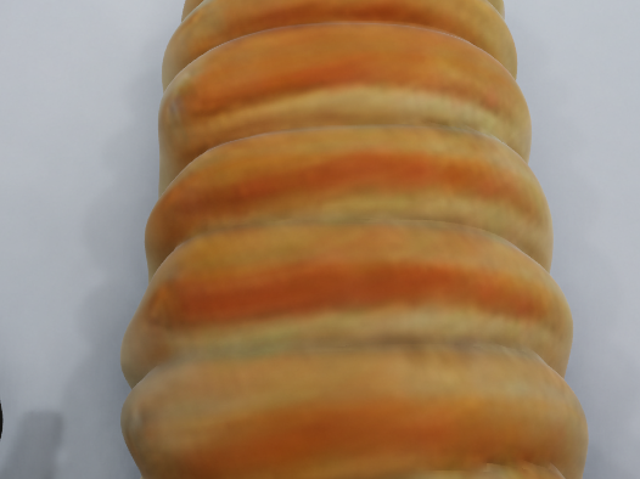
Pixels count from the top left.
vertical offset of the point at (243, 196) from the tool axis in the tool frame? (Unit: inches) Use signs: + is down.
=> -0.7
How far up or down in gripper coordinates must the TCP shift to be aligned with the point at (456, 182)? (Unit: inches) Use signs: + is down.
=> -0.7
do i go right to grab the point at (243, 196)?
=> No.
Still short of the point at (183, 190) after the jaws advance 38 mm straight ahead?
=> No.
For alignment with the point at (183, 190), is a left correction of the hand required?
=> Yes.
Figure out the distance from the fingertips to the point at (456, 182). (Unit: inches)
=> 1.0
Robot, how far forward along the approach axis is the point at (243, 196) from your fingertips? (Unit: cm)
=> 1.2
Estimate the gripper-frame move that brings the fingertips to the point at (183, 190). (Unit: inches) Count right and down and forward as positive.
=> -1.1, -0.6, 0.7
